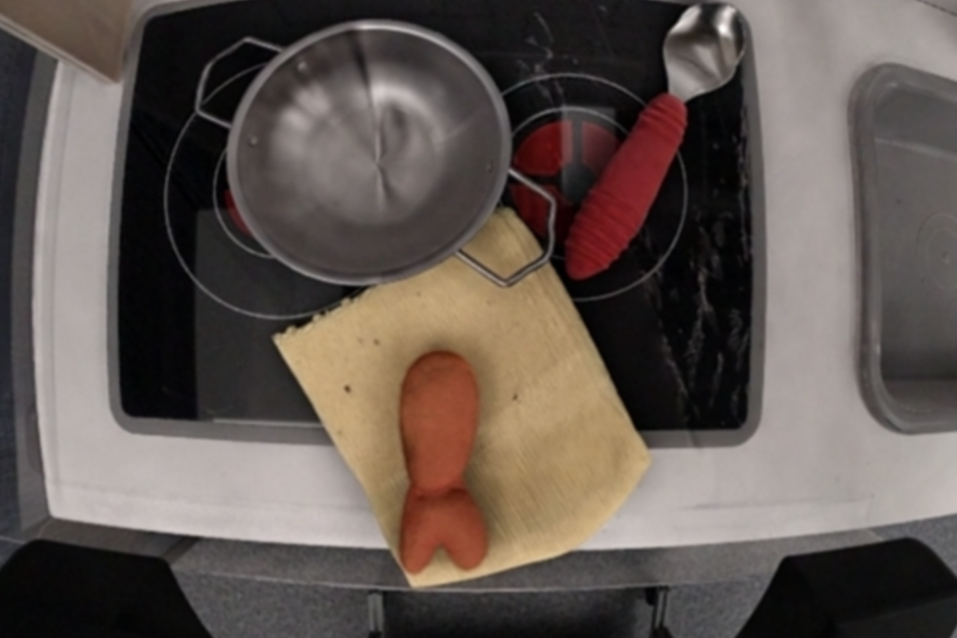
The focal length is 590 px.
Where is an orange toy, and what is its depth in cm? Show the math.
Location: (436, 456)
Edge pixels: (443, 349), (443, 551)
Apparent span = 551 − 349 = 202 px
Actual span ≈ 7.0 cm
Distance from the camera = focal length × actual span ÷ apparent span = 590 × 7.0 ÷ 202 = 20.4 cm
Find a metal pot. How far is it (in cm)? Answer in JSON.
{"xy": [417, 147], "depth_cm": 21.6}
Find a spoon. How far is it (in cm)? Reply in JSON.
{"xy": [616, 216], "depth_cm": 20.4}
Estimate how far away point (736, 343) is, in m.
0.224
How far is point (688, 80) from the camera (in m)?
0.212
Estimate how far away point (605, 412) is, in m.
0.220
